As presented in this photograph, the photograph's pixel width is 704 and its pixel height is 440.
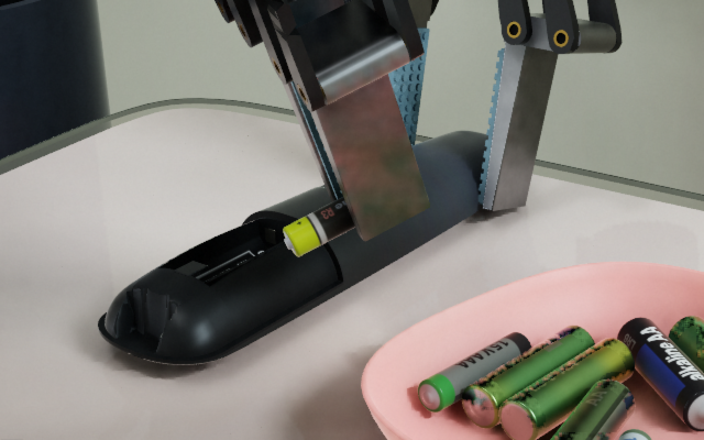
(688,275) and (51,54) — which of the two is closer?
(688,275)

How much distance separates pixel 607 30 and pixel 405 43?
0.179 meters

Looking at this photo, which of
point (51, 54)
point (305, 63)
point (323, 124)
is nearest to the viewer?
point (305, 63)

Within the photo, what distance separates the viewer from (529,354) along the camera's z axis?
1.630ft

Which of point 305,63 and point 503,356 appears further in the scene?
point 503,356

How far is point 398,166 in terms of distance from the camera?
49.4cm

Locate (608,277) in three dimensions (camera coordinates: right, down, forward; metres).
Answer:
(0.083, 0.019, 0.535)

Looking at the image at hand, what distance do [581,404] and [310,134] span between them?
115 mm

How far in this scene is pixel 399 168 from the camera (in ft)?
1.624

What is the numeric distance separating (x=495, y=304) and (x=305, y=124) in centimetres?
8.3

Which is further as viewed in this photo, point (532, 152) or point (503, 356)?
point (532, 152)

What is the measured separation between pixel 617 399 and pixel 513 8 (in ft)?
0.599

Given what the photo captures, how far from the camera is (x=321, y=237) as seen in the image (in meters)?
0.506

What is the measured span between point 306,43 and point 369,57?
0.022m

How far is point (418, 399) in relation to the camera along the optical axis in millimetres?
492

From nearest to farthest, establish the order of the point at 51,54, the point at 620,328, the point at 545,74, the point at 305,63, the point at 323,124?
the point at 305,63, the point at 323,124, the point at 620,328, the point at 545,74, the point at 51,54

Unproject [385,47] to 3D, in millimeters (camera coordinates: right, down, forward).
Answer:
(9, -46, 445)

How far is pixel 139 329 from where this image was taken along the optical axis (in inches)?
21.36

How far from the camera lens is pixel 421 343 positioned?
1.642 feet

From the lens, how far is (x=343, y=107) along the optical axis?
18.70 inches

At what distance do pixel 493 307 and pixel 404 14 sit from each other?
11.7 cm

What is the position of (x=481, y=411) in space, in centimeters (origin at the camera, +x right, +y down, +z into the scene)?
(3.8, 5.6, 48.2)

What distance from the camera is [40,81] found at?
853 millimetres
